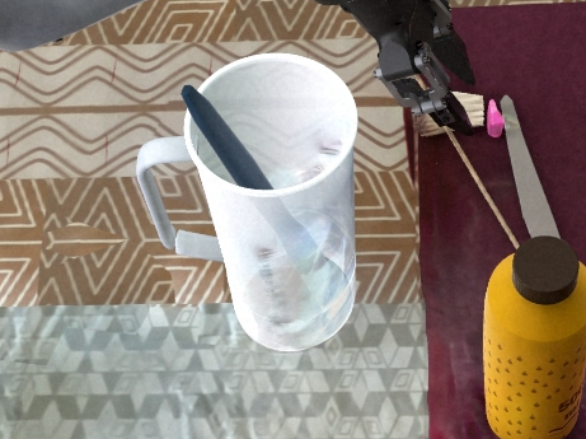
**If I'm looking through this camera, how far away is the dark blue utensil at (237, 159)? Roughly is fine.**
1.0m

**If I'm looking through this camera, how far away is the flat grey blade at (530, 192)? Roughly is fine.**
1.2m

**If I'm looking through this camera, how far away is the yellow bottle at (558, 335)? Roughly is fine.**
1.0m

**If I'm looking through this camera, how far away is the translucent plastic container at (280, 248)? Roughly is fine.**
1.0m

